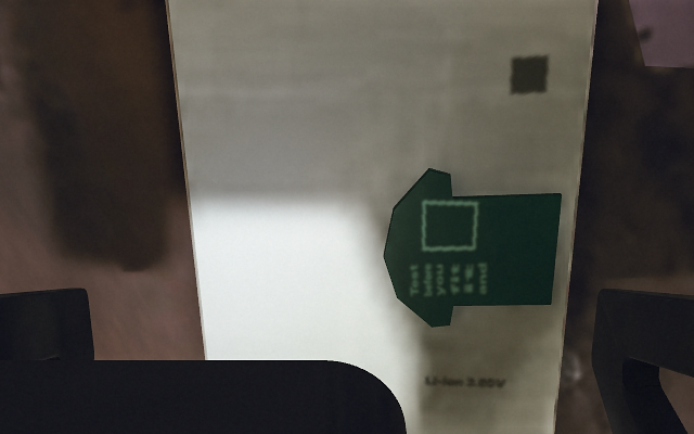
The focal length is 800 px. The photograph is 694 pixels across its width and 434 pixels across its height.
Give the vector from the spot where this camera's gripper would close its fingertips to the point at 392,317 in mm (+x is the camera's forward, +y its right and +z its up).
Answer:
(15, 9, 0)

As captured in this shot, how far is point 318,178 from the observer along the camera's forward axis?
143mm

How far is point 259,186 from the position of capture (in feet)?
0.47

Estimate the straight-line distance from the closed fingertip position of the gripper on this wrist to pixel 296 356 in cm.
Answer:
2.3

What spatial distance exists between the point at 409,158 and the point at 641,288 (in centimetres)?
5.4

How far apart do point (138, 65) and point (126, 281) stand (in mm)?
43

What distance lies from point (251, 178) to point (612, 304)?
6.5 cm

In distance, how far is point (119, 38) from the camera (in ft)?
0.46

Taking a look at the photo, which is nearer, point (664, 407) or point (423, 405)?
point (664, 407)

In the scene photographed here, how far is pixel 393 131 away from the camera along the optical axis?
139 millimetres

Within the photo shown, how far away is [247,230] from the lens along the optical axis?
0.482ft

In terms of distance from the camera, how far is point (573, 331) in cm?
16.0

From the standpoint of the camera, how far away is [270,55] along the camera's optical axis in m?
0.14

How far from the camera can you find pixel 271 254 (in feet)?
0.49

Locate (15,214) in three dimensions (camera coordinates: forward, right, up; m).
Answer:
(0.153, -0.063, 0.001)

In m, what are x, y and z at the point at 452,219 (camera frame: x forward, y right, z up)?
(0.144, 0.019, 0.000)

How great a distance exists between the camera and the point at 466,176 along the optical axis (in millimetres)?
142

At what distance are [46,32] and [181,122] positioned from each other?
0.03 m

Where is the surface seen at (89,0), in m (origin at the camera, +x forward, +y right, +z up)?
(0.137, -0.044, 0.037)

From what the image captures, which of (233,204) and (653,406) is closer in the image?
(653,406)

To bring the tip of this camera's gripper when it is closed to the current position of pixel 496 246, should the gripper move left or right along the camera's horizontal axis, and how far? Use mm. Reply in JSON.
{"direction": "right", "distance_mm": 28}

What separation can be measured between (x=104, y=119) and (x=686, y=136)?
10.5 cm

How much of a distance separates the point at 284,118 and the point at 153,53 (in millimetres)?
26

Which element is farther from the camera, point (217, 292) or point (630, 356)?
point (217, 292)

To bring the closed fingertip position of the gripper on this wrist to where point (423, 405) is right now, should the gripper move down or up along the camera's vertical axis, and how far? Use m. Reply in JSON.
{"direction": "down", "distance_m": 0.019}
